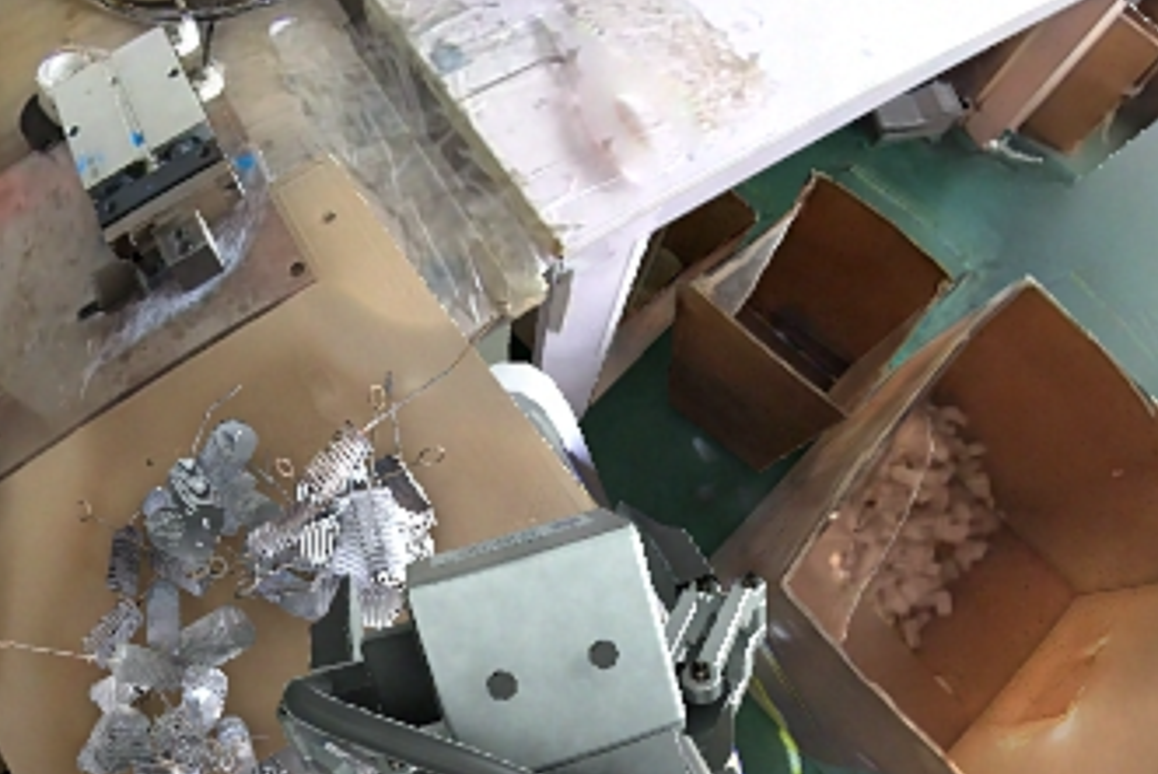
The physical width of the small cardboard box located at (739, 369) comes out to 23.9 cm.
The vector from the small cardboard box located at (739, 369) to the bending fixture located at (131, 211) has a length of 71.9 cm.
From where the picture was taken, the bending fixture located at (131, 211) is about 46.2 cm away.
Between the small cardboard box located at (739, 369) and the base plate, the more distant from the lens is the small cardboard box.
